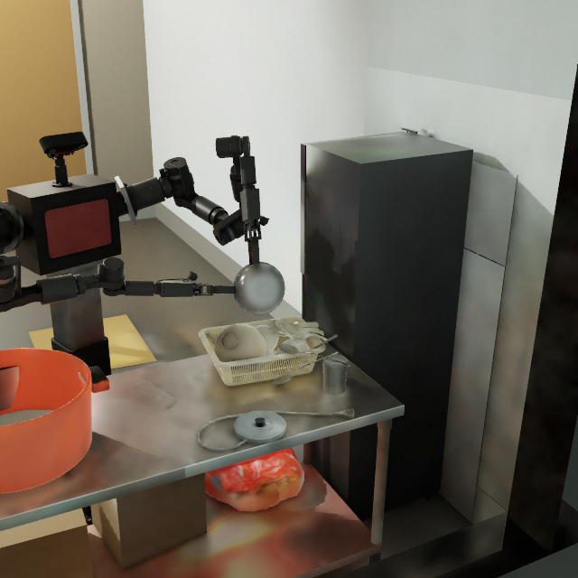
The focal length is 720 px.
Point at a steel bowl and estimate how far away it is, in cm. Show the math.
Pixel: (254, 279)
Edges: (257, 264), (261, 315)
Size in pixels = sqrt((261 - 257)^2 + (315 - 264)^2) = 51 px
Actual size ≈ 15.9 cm
Depth = focal length * actual size / size in pixels = 720 * 15.9 / 51 = 224.5 cm
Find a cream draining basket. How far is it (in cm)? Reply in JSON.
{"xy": [227, 374], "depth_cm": 232.0}
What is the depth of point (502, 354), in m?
2.58
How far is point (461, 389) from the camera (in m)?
2.83
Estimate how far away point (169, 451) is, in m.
2.02
